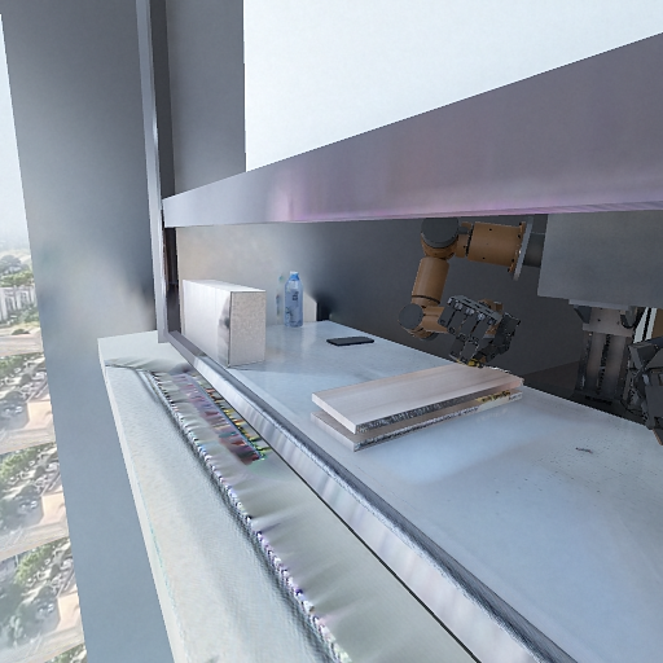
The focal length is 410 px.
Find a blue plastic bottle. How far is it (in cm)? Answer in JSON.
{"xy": [290, 304], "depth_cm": 178.3}
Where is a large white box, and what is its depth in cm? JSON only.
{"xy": [232, 325], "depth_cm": 120.0}
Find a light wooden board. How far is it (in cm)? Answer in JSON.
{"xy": [347, 418], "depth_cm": 77.9}
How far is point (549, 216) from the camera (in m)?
1.23
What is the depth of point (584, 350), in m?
1.43
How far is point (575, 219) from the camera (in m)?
1.18
